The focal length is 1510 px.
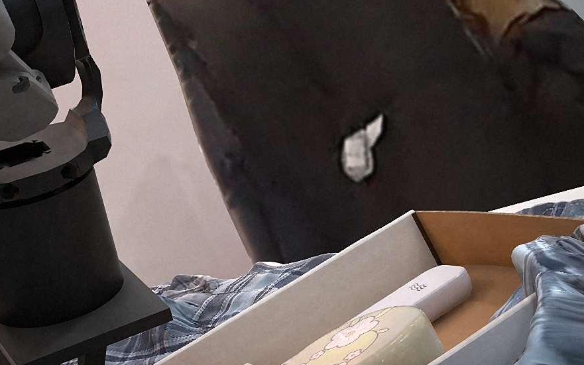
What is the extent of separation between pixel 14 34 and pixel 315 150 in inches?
67.21

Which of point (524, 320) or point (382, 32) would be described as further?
point (382, 32)

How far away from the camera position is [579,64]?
6.901 feet

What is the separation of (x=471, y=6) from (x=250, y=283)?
1188 millimetres

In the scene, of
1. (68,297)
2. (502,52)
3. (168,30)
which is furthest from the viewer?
(168,30)

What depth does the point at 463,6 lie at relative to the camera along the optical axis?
6.974 ft

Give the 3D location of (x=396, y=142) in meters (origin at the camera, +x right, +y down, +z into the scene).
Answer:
(0.153, -0.059, 2.194)

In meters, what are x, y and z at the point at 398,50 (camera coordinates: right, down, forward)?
(0.152, -0.190, 2.154)

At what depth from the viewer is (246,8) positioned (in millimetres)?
2207

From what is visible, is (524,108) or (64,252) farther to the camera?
(524,108)

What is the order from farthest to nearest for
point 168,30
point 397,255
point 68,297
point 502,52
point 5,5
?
point 168,30 → point 502,52 → point 397,255 → point 68,297 → point 5,5

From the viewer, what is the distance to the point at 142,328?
607 millimetres

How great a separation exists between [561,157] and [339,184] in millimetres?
330

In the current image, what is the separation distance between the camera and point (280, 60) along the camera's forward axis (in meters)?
2.203

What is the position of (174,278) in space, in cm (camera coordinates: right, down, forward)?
(-8.5, 7.0, 109.2)

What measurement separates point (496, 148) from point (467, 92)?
94mm

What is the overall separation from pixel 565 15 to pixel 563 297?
5.207 feet

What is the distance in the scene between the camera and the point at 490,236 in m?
0.766

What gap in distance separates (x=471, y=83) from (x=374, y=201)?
230 mm

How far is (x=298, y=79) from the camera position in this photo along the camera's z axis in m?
2.202

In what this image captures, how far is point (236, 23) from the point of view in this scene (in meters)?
2.230

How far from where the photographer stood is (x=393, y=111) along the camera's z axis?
2182 mm

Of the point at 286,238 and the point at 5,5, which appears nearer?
the point at 5,5
